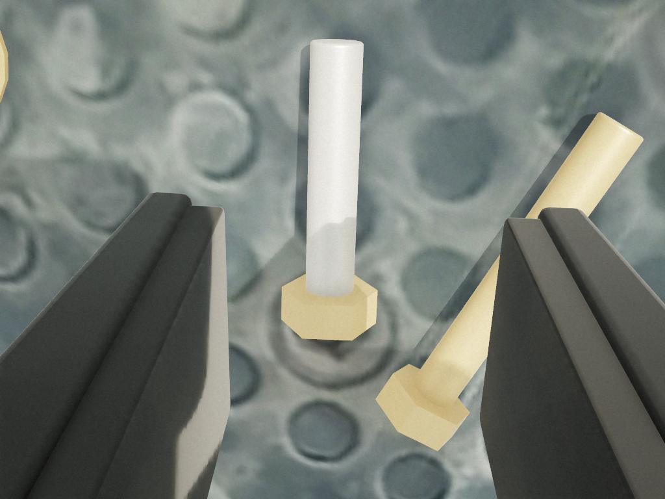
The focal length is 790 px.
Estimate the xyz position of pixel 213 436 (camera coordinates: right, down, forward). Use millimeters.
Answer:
(-11, 17, 70)

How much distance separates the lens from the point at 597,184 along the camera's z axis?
0.121 meters

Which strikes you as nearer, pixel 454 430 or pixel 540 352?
pixel 540 352

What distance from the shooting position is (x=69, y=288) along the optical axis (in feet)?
0.176

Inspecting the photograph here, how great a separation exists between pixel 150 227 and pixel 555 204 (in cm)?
7.8

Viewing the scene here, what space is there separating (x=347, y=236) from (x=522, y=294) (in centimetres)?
6.4

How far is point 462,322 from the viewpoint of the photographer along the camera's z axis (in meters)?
0.132

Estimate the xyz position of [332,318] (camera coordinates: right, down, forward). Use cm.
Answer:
(0.0, 1.1, 12.6)

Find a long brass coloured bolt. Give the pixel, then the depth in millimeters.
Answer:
(439,386), 134 millimeters

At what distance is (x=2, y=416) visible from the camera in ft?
0.133

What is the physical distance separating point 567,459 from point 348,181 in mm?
78

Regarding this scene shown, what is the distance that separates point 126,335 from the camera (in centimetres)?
5.0

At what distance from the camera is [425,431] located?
13.4cm

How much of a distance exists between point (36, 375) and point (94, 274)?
0.042 ft

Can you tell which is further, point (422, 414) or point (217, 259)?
point (422, 414)

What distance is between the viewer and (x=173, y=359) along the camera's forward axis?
52mm

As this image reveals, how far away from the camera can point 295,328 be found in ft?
0.422

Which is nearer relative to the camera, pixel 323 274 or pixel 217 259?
pixel 217 259
